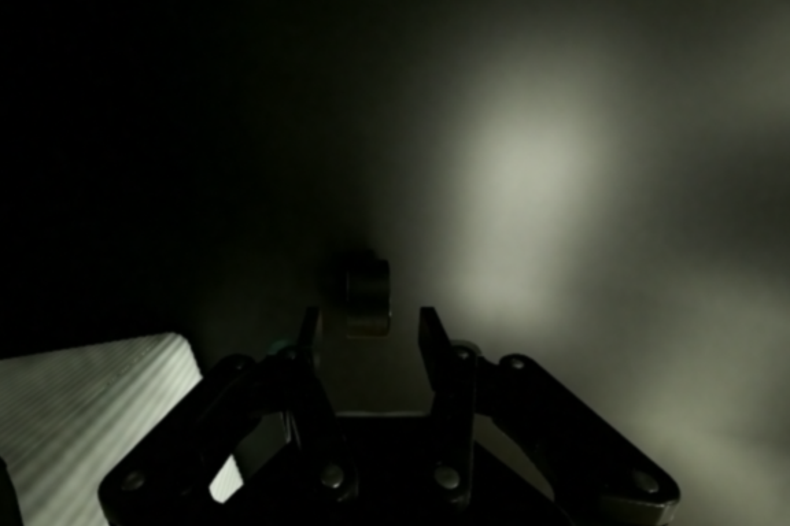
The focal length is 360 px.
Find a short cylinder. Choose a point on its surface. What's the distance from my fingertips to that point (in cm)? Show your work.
Where the fingertips would meet: at (370, 321), depth ≈ 18.4 cm
Short cylinder: at (373, 286), depth ≈ 20.0 cm
Ahead = object depth - fingertip depth = 20.0 - 18.4 = 1.6 cm
Right of the fingertips ≈ 0.2 cm
Down from the fingertips ≈ -1.7 cm
Total distance = √(ahead² + right² + down²) = √(1.6² + 0.2² + (-1.7)²) = 2.3 cm
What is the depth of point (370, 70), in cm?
20.2
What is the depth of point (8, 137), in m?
0.21
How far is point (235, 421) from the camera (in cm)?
13.3
